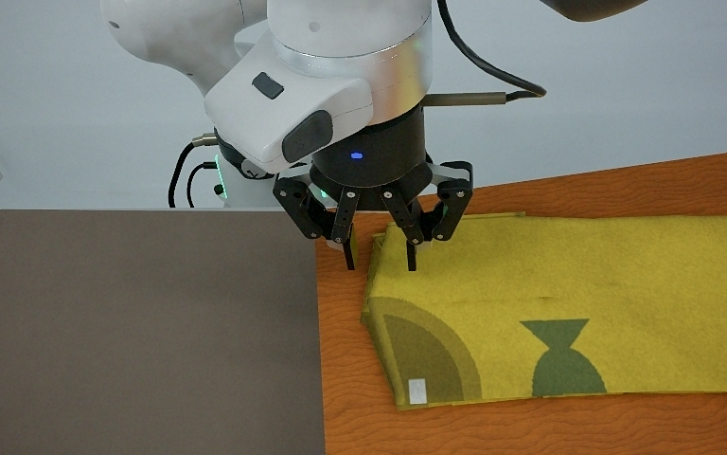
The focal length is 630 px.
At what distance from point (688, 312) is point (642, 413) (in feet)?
0.31

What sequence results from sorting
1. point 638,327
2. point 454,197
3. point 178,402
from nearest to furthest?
point 454,197 < point 638,327 < point 178,402

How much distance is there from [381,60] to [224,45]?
0.42 metres

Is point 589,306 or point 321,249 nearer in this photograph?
point 589,306

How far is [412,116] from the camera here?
36.6cm

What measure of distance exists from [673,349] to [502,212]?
0.612 feet

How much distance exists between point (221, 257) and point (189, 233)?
0.199 ft

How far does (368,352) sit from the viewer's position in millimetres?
500

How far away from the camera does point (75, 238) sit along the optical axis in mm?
776

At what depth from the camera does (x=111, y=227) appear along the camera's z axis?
782 mm

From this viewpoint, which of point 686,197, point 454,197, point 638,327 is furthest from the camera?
point 686,197

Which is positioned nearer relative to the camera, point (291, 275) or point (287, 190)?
point (287, 190)

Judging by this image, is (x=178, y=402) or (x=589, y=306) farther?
(x=178, y=402)

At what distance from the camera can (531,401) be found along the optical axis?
1.505 feet

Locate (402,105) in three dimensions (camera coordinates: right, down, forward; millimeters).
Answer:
(21, -66, 343)

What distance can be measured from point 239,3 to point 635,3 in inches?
18.91

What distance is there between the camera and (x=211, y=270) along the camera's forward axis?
718 millimetres

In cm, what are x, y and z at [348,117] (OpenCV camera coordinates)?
(-0.8, -5.8, 33.1)

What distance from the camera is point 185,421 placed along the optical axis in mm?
597

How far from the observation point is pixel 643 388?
0.45 metres

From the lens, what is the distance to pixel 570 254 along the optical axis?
52.8cm

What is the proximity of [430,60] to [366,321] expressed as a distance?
0.24m

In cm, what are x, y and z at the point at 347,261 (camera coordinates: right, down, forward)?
(-1.2, 2.7, 49.7)
